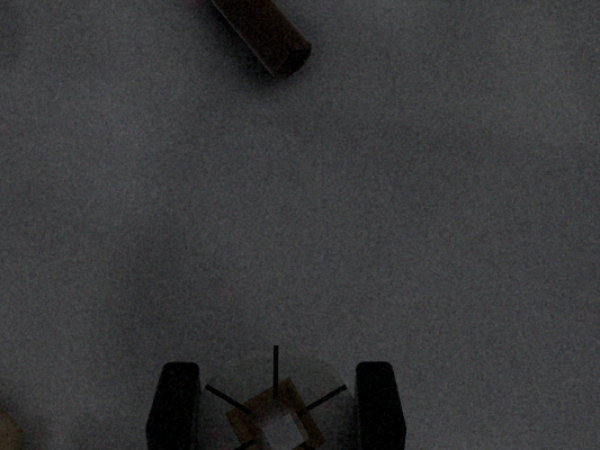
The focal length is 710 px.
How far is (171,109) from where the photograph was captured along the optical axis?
0.877ft

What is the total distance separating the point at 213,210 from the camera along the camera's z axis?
0.255 meters

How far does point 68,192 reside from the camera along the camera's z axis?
10.13 inches

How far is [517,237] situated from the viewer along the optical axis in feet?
0.826

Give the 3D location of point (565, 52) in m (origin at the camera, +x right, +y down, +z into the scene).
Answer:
(0.102, -0.067, 0.274)

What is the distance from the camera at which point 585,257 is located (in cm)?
25.0

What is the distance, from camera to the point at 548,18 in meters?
0.279

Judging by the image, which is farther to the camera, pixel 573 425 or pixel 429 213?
pixel 429 213

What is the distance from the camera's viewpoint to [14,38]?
27.7cm

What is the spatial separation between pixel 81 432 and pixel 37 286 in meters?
0.053

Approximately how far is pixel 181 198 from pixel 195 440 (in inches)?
5.53

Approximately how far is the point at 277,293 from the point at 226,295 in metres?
0.018

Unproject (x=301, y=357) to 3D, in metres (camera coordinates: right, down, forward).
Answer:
(0.000, 0.024, 0.131)

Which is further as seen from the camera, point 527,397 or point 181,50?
point 181,50

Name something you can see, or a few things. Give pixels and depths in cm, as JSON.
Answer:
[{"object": "brown cylinder", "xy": [275, 46], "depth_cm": 25.6}]

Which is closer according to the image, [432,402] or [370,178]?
[432,402]

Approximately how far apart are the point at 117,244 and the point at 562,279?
0.514ft

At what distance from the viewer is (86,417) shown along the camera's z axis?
9.20 inches
